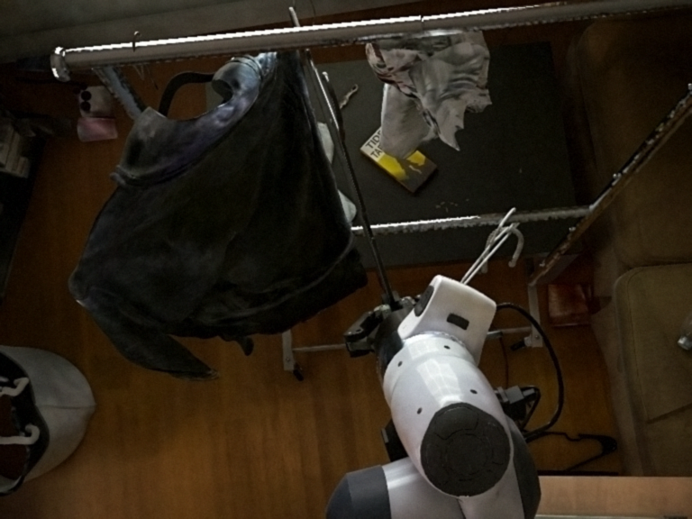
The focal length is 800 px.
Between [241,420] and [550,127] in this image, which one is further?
[241,420]

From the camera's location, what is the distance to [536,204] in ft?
6.522

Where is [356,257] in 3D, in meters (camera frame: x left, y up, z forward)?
(-0.021, 0.005, 1.652)

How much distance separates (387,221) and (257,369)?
0.685m

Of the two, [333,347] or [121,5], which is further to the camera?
[121,5]

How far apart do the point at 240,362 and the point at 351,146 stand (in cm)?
76.8

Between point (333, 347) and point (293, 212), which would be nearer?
point (293, 212)

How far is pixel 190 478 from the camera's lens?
7.662ft

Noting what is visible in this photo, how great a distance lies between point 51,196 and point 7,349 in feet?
1.809

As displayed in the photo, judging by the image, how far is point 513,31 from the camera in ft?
8.470

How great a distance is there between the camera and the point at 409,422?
62.4 cm

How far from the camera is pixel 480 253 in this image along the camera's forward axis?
1969mm

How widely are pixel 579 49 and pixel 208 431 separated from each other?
4.914 ft

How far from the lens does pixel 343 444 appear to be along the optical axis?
2331mm

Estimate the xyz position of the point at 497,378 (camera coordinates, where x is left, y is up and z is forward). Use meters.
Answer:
(-0.444, -0.349, 2.347)

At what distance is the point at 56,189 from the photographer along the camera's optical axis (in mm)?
2553

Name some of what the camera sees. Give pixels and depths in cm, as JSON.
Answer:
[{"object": "patterned cloth", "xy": [426, 97], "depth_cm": 85.1}, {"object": "clothes hanger", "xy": [372, 244], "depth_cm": 89.1}, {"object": "basket", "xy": [39, 414], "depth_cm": 207.6}, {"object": "clothes rack", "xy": [311, 38], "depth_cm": 81.5}, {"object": "white hanger", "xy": [490, 245], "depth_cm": 162.4}, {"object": "black garment", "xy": [195, 256], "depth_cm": 112.0}]

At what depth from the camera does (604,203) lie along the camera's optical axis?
4.834ft
